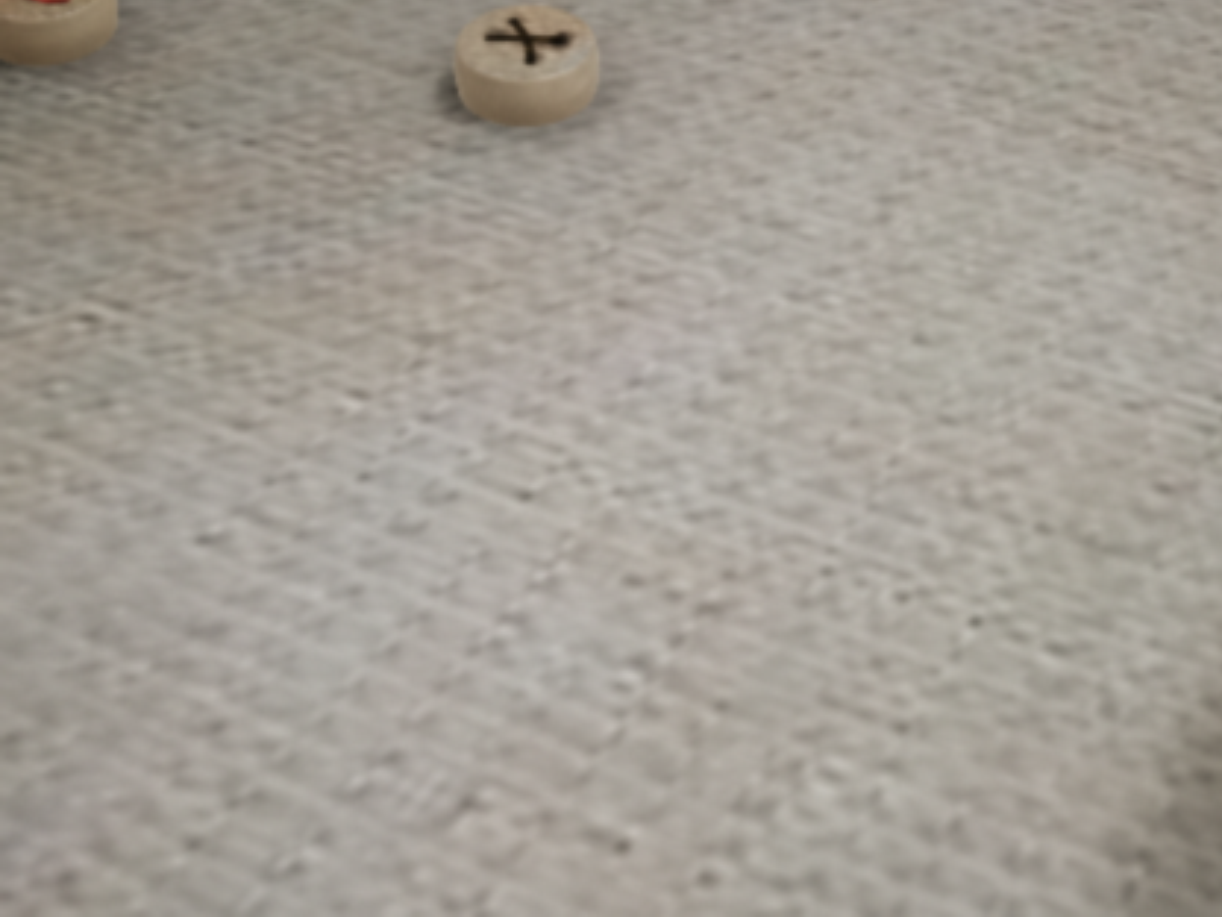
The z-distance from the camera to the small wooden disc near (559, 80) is 48 cm.
